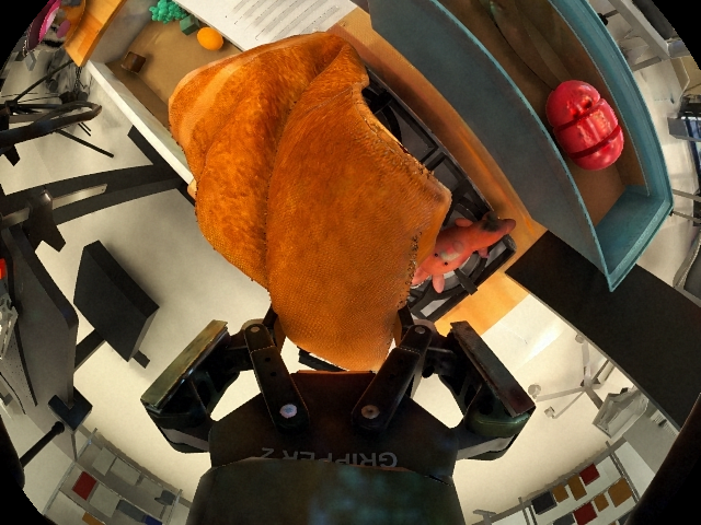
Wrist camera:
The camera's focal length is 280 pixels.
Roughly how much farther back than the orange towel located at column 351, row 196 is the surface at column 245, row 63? approximately 3.1 centimeters
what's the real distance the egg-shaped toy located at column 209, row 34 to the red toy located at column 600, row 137 approximately 43.7 centimeters
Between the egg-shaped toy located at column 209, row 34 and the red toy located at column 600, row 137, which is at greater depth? the egg-shaped toy
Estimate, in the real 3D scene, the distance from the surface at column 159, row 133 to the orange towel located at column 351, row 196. approximately 33.4 centimeters
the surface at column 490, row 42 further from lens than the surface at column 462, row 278 no
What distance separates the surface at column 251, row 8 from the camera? approximately 19.6 centimeters
